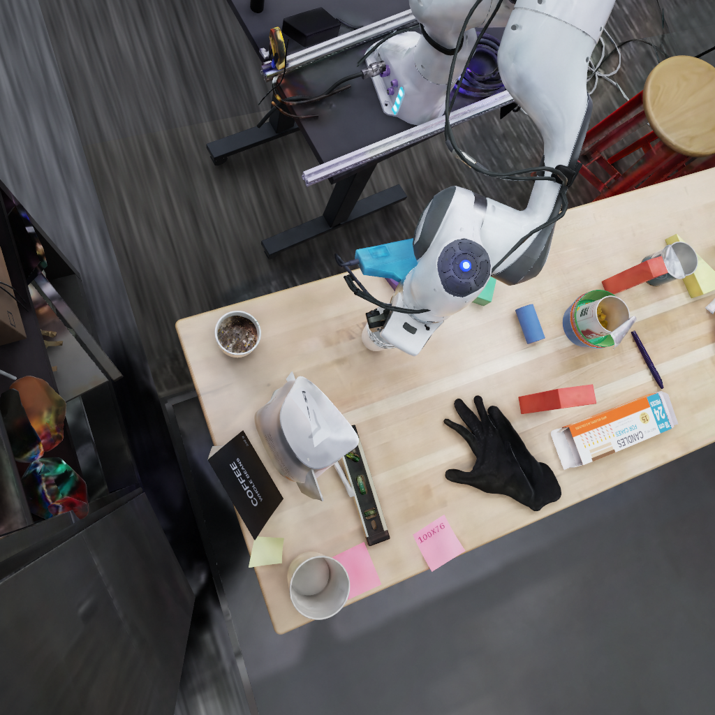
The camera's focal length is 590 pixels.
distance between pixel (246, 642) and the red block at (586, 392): 4.9ft
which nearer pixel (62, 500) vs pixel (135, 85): pixel (62, 500)
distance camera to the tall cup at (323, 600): 3.4ft
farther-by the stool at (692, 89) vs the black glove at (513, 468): 2.3ft
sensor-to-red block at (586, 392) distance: 3.6ft
